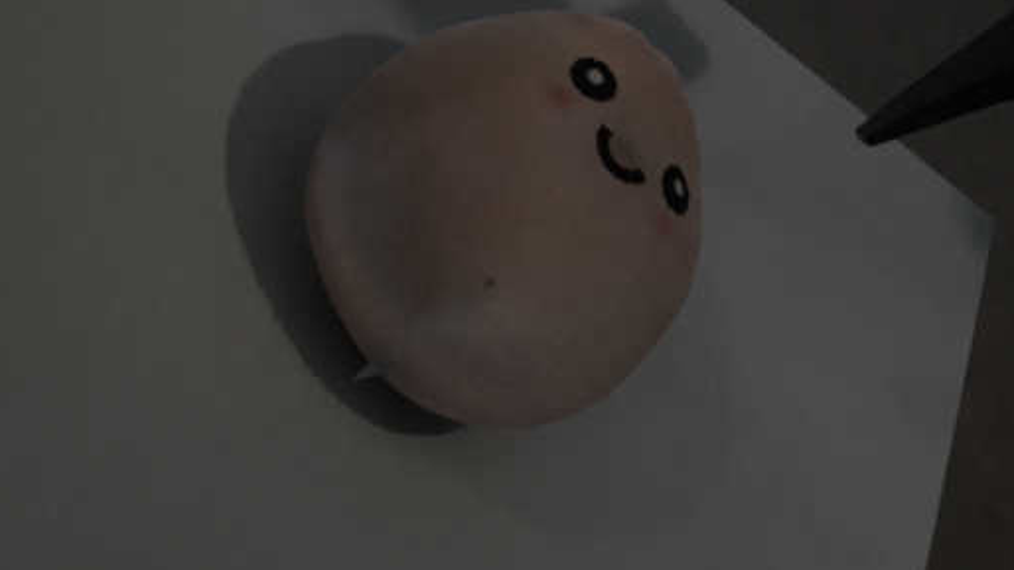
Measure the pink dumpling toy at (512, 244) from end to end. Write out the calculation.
True span ≈ 9.0 cm
Opposite edges: (475, 20), (542, 423)
Span in the image = √((542 − 475)² + (423 − 20)²) = 409 px
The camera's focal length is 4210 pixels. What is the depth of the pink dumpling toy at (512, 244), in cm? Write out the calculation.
Depth = focal length × true span ÷ span in the image = 4210 × 9.0 ÷ 409 = 92.6 cm
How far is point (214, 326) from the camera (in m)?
0.916
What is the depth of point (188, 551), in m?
0.886
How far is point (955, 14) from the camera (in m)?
2.406
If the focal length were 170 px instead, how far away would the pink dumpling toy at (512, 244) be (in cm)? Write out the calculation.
Depth = focal length × true span ÷ span in the image = 170 × 9.0 ÷ 409 = 3.7 cm
